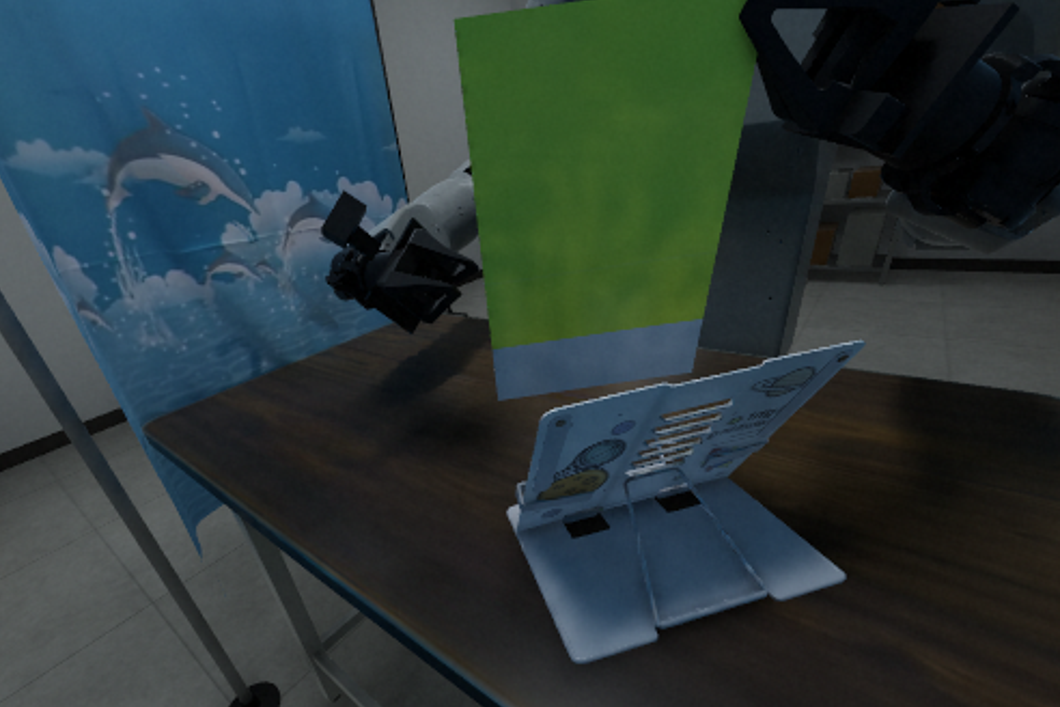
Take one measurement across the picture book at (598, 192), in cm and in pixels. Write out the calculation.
Actual span ~ 16.3 cm
Edges: (476, 206), (732, 177)
Span in pixels = sqrt((732 - 476)**2 + (206 - 177)**2) = 258 px
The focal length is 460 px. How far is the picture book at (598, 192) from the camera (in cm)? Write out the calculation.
Distance from the camera = focal length * actual span / span in pixels = 460 * 16.3 / 258 = 29.1 cm
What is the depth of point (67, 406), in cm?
67.8
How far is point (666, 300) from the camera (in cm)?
34.3
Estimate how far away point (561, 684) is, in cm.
29.2
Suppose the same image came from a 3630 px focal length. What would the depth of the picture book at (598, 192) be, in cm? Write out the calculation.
Distance from the camera = focal length * actual span / span in pixels = 3630 * 16.3 / 258 = 229.3 cm
